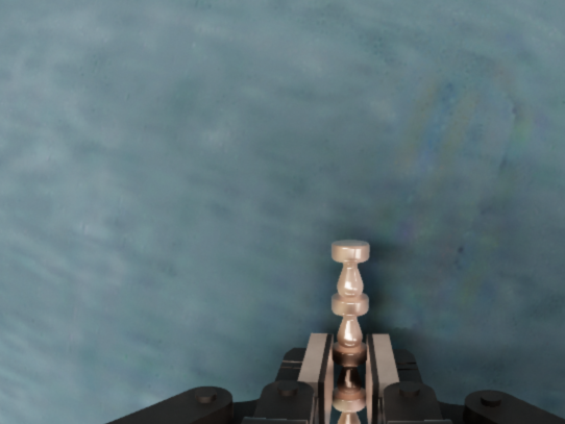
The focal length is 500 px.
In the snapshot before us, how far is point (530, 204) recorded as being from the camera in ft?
0.488

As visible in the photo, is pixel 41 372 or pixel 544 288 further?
pixel 41 372

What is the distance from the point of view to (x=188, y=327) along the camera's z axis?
17.0 cm

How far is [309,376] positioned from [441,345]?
0.060 meters

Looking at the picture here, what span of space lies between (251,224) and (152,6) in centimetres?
8.1

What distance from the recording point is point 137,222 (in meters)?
0.168

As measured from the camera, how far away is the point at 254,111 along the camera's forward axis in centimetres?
15.7

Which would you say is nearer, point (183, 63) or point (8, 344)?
point (183, 63)

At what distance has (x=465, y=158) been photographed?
0.492 ft

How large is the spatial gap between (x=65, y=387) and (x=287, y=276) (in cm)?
10.4

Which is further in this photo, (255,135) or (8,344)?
(8,344)

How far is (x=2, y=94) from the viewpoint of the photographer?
0.170m

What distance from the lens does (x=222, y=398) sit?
4.24 inches

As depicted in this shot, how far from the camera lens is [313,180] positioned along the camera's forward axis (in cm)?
15.7

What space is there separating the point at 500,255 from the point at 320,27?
94 mm

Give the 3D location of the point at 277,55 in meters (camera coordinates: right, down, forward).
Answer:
(-0.002, -0.049, 0.154)

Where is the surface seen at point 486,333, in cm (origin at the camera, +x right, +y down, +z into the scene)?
(6.8, 4.2, 15.6)
